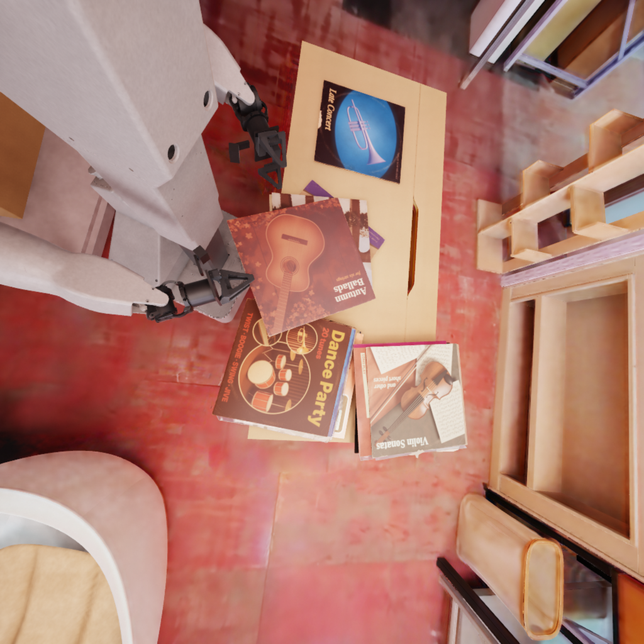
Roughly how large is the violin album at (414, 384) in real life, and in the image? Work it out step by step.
Actual size ≈ 32.0 cm
Edges: (412, 345), (419, 454)
Apparent size = √((419 - 412)² + (454 - 345)²) = 109 px
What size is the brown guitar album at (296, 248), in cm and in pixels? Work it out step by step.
Actual size ≈ 31.2 cm
Edges: (282, 208), (322, 318)
Apparent size = √((322 - 282)² + (318 - 208)²) = 117 px
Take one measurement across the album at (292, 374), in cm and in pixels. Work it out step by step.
Actual size ≈ 31.2 cm
Edges: (229, 356), (338, 387)
Apparent size = √((338 - 229)² + (387 - 356)²) = 113 px
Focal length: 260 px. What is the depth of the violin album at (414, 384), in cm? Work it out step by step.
Distance = focal length · actual size / apparent size = 260 · 32.0 / 109 = 76.3 cm
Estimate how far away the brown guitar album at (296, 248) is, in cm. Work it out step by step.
Distance = focal length · actual size / apparent size = 260 · 31.2 / 117 = 69.3 cm
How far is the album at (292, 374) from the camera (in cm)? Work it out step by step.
Distance = focal length · actual size / apparent size = 260 · 31.2 / 113 = 71.8 cm
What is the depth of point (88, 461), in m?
0.925
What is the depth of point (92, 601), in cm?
102.4
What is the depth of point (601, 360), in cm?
141.3
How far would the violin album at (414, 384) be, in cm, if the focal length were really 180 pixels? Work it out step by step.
Distance = focal length · actual size / apparent size = 180 · 32.0 / 109 = 52.8 cm
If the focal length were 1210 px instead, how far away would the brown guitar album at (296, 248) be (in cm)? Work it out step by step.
Distance = focal length · actual size / apparent size = 1210 · 31.2 / 117 = 322.7 cm
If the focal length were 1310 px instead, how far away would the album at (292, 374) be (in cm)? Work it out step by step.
Distance = focal length · actual size / apparent size = 1310 · 31.2 / 113 = 361.7 cm
